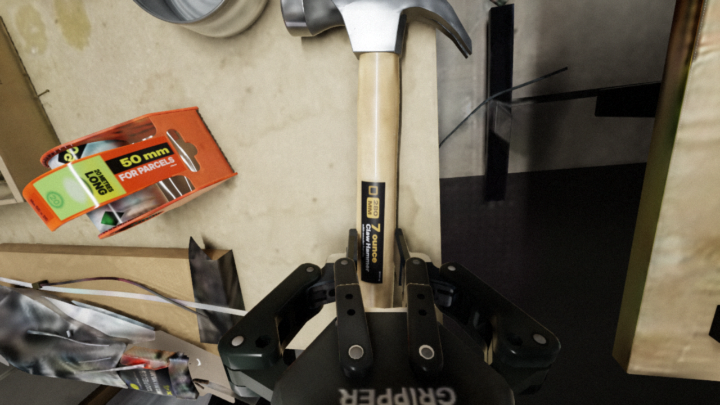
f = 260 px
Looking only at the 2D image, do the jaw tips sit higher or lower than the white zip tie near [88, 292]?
higher
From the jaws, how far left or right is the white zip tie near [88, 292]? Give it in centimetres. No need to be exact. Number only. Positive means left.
26
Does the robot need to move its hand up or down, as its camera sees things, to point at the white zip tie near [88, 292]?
down
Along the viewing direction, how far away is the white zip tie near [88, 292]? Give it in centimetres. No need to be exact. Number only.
24
